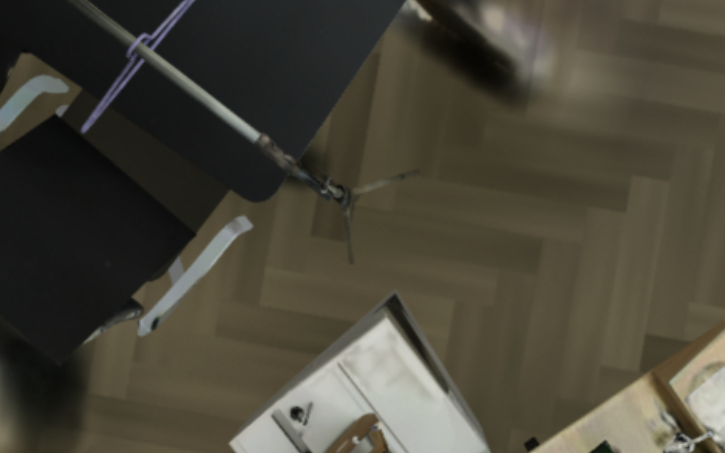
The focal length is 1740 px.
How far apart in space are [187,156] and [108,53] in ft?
0.934

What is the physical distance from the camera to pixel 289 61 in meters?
3.787

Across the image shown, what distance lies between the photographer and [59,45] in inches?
149.45

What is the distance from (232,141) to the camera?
12.444 ft

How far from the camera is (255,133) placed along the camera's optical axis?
303.1cm

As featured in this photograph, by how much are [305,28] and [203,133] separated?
1.048 ft

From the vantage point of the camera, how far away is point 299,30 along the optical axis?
3.785m

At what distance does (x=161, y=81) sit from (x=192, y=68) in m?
0.073

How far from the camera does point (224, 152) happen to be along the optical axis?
149.36 inches

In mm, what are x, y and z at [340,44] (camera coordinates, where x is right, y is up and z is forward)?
(-48, 398, 3784)

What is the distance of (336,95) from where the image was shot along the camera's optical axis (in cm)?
378.6

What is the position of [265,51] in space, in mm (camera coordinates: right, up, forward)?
(-213, 381, 3787)

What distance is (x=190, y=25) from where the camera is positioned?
12.433ft

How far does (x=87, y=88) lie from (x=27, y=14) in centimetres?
21.0
